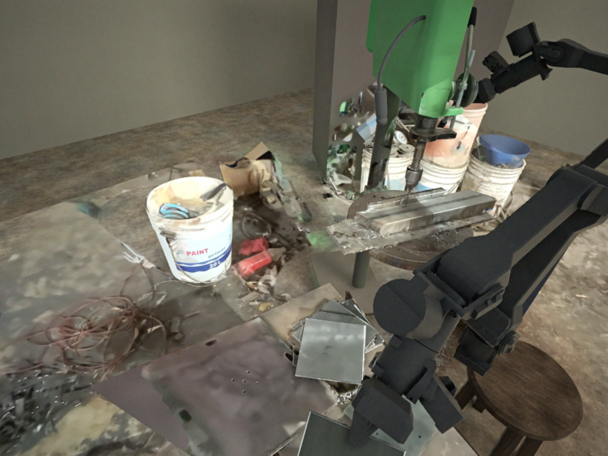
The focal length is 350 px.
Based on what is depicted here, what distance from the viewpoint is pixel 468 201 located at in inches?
39.86

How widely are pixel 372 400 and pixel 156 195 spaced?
4.697ft

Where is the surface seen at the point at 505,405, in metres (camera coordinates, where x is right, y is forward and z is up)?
(0.478, 0.803, -0.421)

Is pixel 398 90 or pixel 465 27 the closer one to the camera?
pixel 465 27

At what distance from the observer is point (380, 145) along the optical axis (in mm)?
1134

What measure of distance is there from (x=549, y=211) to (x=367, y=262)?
3.414 ft

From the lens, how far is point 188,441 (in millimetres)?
495

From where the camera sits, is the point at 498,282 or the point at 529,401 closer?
the point at 498,282

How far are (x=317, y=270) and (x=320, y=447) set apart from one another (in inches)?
45.51

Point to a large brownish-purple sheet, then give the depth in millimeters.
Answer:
(254, 380), 608 millimeters

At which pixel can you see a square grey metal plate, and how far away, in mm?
(343,354), 660 mm

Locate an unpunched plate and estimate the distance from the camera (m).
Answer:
(340, 315), 0.737 m

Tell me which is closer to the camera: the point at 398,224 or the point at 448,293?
the point at 448,293

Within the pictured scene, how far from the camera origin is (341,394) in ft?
2.010

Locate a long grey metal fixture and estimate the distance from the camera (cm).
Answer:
[379,216], 92.6 cm

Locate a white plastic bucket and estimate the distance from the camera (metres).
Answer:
(179, 227), 1.387 metres

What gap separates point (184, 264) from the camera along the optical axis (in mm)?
1531

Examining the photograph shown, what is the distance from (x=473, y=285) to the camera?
0.381m

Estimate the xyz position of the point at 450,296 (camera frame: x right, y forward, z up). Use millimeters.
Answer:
(163, 379, -76)

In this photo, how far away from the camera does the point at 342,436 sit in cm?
43.6

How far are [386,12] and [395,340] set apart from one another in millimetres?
867

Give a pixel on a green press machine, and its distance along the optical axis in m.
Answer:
(419, 60), 0.740 m

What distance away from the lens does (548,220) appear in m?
0.401
